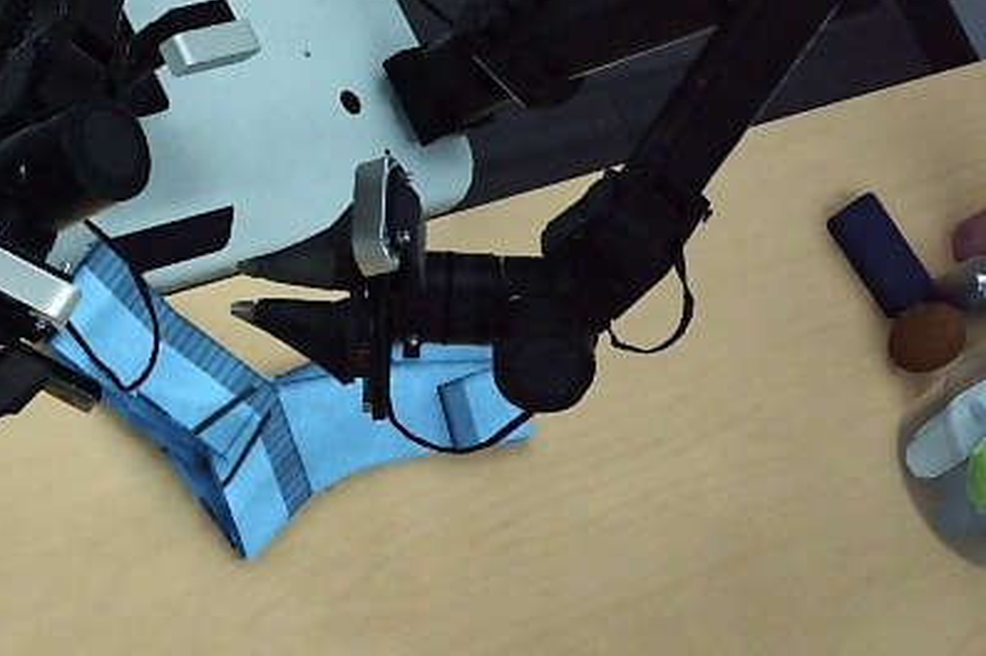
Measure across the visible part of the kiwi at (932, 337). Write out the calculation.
Actual size: about 5.6 cm
Endpoints: (889, 337), (965, 337)
Apparent size = 965 - 889 = 76 px
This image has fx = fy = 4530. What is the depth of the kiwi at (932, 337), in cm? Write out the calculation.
Distance = focal length * actual size / apparent size = 4530 * 5.6 / 76 = 333.8 cm
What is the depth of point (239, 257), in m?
3.035
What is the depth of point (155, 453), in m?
2.879
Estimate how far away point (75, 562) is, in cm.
278.9
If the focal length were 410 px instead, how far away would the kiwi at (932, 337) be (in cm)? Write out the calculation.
Distance = focal length * actual size / apparent size = 410 * 5.6 / 76 = 30.2 cm
